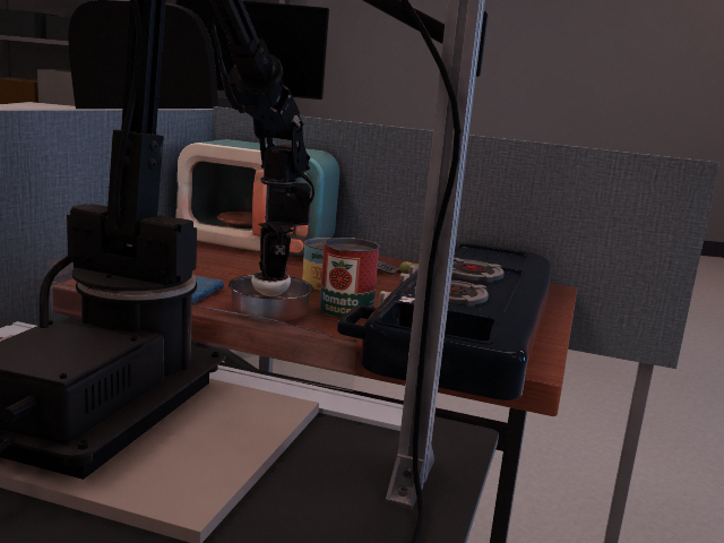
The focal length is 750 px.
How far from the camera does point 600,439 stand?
2.218 meters

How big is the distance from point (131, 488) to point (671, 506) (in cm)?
174.3

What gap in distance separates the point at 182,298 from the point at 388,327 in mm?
208

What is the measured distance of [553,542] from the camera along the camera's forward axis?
5.577 ft

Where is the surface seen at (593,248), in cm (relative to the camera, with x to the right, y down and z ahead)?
(33.4, -3.4, 108.2)

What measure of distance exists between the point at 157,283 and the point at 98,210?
0.079 m

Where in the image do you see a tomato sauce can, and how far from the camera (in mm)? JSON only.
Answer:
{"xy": [343, 284], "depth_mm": 859}

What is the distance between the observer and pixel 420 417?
20.38 inches

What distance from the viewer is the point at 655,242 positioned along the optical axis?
105.4cm

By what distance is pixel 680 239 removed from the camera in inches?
41.08

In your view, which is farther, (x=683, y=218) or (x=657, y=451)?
(x=657, y=451)

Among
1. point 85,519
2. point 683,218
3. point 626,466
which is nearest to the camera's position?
point 85,519

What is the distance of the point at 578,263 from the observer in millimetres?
1093

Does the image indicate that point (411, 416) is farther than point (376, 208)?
No

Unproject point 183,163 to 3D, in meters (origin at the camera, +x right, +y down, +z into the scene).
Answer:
(-0.269, -0.163, 1.130)

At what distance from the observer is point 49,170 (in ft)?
3.188

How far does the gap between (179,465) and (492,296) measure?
450 millimetres

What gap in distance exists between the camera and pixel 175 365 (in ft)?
2.013
